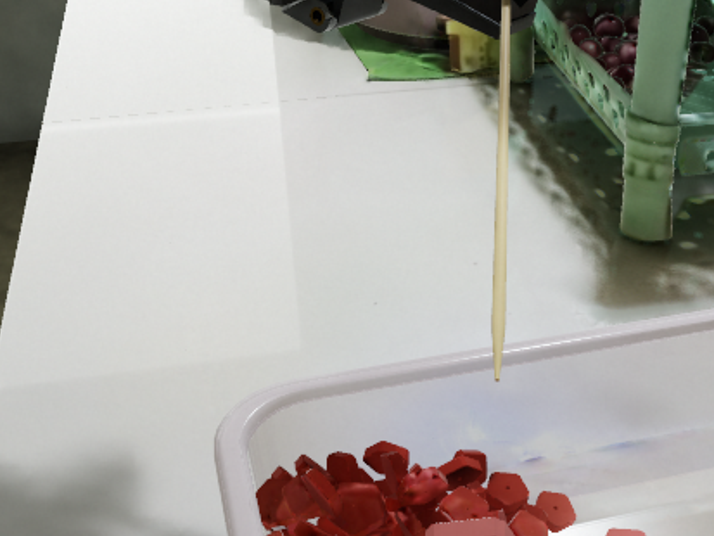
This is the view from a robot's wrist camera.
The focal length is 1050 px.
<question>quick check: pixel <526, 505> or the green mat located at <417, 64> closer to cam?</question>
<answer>Pixel <526, 505></answer>
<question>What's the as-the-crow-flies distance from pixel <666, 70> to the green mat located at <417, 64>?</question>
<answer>32cm</answer>
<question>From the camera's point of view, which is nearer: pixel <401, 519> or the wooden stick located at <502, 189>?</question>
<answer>The wooden stick located at <502, 189></answer>
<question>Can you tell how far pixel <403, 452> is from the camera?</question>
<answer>34cm</answer>
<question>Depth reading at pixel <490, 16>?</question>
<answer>32cm</answer>
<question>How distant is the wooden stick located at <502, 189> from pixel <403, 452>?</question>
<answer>14cm</answer>
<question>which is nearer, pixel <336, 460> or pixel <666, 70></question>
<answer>Pixel <336, 460></answer>
